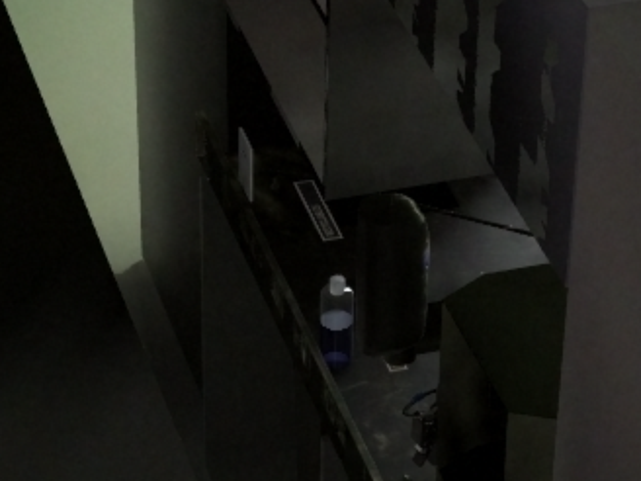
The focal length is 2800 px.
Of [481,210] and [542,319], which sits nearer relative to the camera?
[542,319]

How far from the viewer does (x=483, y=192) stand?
17.437 ft

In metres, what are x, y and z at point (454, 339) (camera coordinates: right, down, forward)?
(0.191, 0.141, 3.987)

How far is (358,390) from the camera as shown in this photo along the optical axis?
4.83 metres

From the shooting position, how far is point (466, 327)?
3.86 meters

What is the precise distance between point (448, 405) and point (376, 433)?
2.290 feet

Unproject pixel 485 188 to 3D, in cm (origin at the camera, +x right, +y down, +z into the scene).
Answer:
(31.4, -9.9, 532.5)

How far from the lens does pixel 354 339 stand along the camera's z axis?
4948 mm

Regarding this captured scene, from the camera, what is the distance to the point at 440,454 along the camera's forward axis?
4.10m

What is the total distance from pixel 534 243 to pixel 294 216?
45.3 cm

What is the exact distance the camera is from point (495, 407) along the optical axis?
4094mm

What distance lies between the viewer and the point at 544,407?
146.59 inches

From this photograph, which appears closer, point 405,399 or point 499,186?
point 405,399

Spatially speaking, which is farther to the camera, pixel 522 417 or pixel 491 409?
pixel 491 409

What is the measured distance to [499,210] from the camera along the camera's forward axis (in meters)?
5.27

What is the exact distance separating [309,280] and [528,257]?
0.41m

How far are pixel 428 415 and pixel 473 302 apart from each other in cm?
48.3

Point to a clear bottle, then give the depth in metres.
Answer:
(342, 333), 4.827 metres
